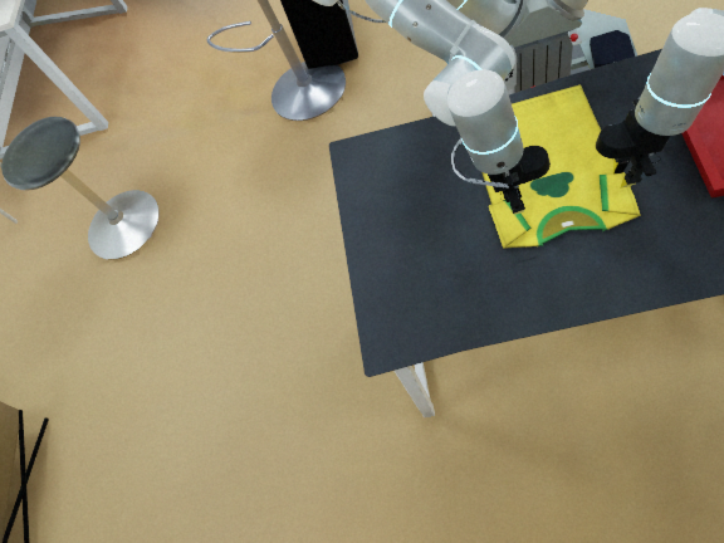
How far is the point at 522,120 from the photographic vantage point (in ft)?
5.026

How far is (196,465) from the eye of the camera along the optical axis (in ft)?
6.921

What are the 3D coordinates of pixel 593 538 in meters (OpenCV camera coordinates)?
(0.677, 0.783, 1.731)

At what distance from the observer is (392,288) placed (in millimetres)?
1408

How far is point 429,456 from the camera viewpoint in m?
1.937

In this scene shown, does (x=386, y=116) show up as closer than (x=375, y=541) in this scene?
No

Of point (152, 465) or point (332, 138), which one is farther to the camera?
point (332, 138)

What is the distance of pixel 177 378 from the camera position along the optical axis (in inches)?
90.17

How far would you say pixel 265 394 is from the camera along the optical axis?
85.53 inches

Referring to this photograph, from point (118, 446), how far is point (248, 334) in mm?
666

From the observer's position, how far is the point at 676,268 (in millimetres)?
1272

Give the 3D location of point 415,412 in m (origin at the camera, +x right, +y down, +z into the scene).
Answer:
(0.182, 0.490, 2.012)

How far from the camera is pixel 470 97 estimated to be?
975 millimetres

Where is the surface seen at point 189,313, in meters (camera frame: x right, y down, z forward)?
(-0.739, 0.179, 2.418)

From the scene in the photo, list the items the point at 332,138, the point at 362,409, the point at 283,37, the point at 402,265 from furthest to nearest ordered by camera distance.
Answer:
1. the point at 332,138
2. the point at 283,37
3. the point at 362,409
4. the point at 402,265

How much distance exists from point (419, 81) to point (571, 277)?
5.409ft

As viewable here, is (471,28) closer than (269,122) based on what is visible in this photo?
Yes

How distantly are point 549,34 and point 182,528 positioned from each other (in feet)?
6.618

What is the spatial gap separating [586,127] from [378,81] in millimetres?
1466

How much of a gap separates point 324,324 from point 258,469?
1.917 feet

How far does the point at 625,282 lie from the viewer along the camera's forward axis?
4.213ft

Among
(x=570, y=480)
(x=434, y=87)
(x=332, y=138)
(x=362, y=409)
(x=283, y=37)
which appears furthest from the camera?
(x=332, y=138)

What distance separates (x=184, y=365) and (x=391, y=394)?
0.869m
